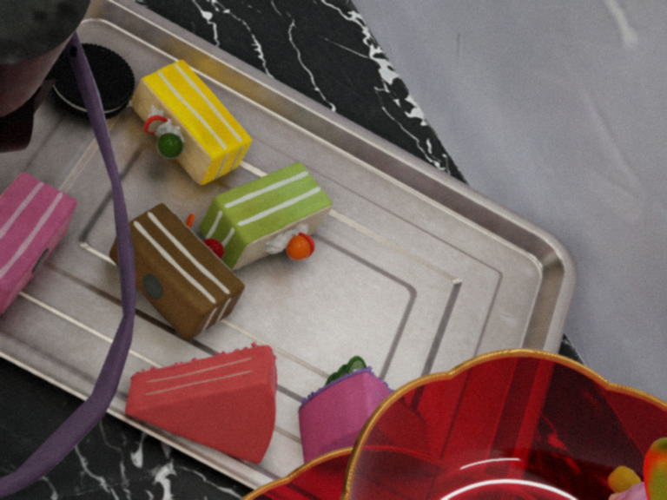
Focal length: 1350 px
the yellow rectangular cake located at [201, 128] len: 7.0 cm
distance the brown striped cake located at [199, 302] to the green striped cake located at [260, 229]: 6.2 cm
